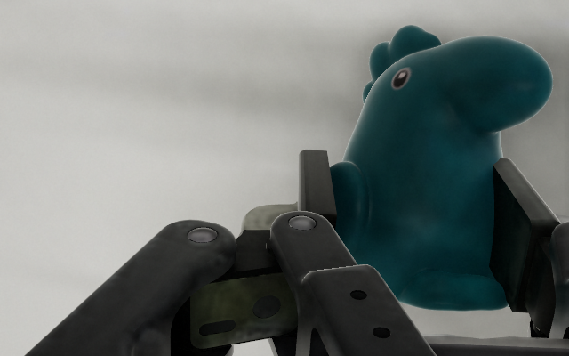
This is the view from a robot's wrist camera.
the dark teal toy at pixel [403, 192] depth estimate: 0.153 meters
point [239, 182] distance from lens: 0.239 meters
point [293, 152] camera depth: 0.229 meters
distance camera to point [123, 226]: 0.261 meters
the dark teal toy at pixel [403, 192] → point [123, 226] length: 0.142 meters
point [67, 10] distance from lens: 0.237 meters
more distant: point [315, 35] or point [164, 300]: Point [315, 35]
